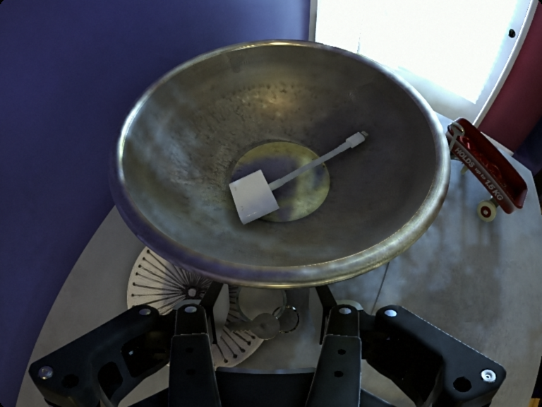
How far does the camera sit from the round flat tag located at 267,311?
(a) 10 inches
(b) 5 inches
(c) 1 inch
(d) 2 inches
(b)
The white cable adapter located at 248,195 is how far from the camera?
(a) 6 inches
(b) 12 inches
(a)
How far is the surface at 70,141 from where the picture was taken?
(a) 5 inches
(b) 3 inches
(a)
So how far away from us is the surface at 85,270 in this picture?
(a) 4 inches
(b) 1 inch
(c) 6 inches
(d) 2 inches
(c)
